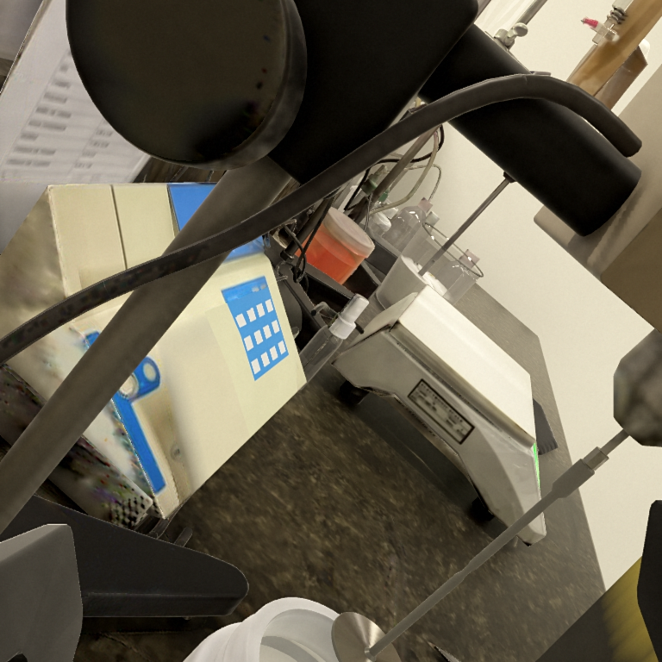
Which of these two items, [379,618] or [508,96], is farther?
[379,618]

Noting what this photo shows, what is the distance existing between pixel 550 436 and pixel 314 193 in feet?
3.781

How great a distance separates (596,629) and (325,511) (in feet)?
0.727

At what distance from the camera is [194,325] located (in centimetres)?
47.6

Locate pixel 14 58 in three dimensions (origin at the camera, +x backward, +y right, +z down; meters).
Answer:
(-0.387, -0.172, -0.148)

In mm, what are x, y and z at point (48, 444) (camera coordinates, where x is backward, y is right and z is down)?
(-221, -88, 35)

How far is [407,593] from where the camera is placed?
54.6 cm

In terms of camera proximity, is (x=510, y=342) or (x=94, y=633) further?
(x=510, y=342)

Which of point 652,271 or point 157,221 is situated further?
point 157,221

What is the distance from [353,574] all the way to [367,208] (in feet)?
2.538

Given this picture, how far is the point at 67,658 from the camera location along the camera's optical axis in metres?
0.082

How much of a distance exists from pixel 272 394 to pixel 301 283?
1.160 ft

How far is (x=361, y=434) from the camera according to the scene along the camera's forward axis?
72.5cm

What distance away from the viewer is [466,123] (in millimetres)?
178

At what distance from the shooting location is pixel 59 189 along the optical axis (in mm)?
365

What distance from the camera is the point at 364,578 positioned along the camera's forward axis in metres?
0.523

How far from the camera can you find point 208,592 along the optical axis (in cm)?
35.3
